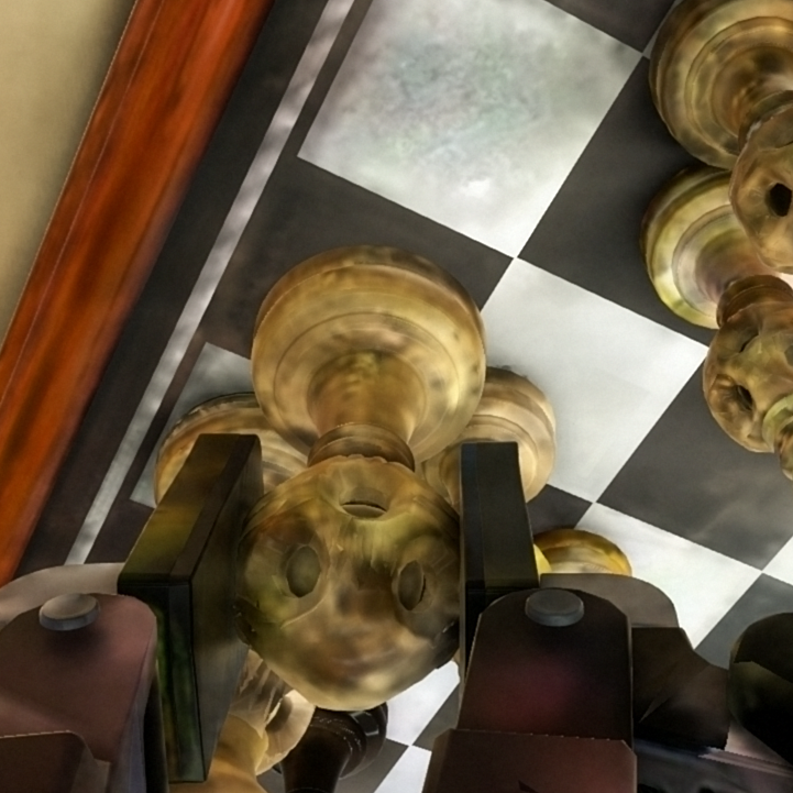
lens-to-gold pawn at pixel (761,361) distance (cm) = 16.1
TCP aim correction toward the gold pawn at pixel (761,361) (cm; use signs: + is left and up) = (-5.0, 1.1)
